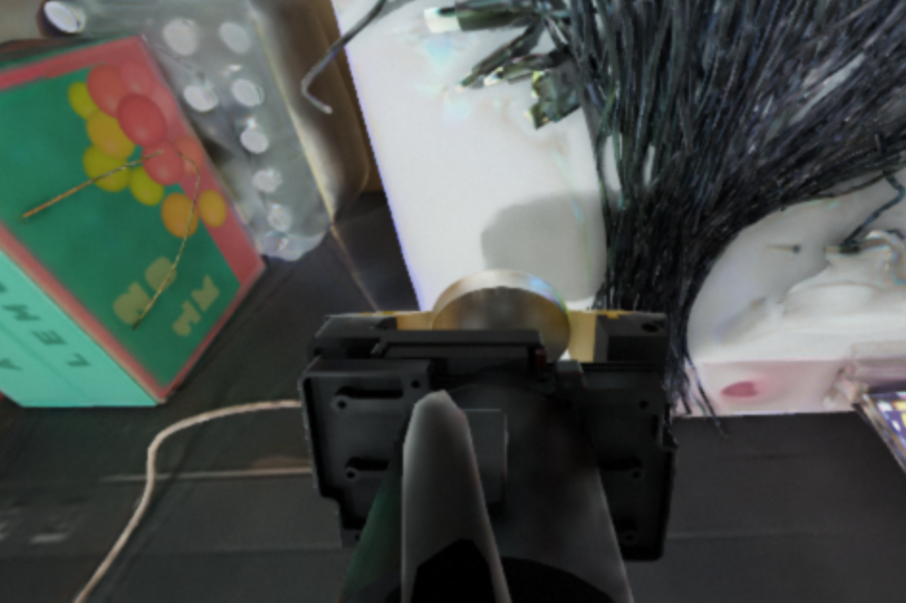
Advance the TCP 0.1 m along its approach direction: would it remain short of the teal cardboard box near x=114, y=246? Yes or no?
Yes
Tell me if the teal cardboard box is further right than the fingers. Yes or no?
No
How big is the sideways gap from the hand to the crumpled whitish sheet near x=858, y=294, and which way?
0.224 m right or so.
